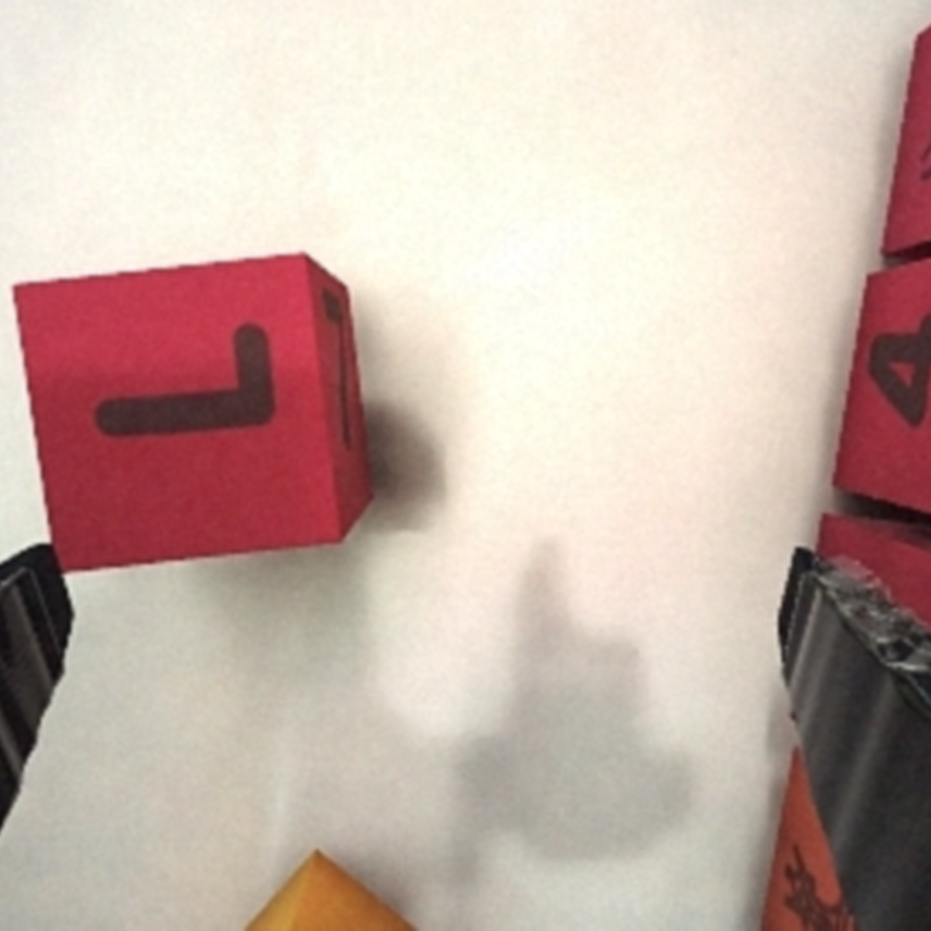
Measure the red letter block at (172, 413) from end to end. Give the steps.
Actual span ≈ 6.1 cm
Edges: (34, 429), (360, 392)
Apparent span = √((360 − 34)² + (429 − 392)²) = 328 px
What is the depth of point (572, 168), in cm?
18.2
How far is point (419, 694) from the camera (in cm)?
19.1
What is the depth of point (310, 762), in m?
0.192
